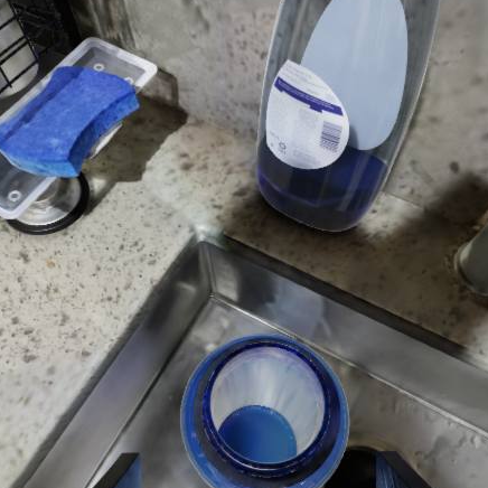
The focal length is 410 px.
Input: Give me the side offset to the dish soap bottle located at (352, 115), measured from the fingertips. Measure in meters. Round it.
Output: 0.06 right
Input: Give me the side offset to the blue water bottle located at (274, 421), measured from the fingertips. Measure in meters. Round it.
Output: 0.03 right
Input: Give me the side offset to the blue sponge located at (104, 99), measured from the fingertips. Measure in meters. Round it.
Output: 0.12 left
Input: Give me the side offset to the spot at pixel (452, 39), measured from the fingertips. Measure in meters. Round it.
Output: 0.13 right
Input: How far forward along the approach axis does the blue water bottle located at (274, 421) sit relative to the gripper's fingertips? Measure in meters. Round it. Just the number.
Output: 0.29
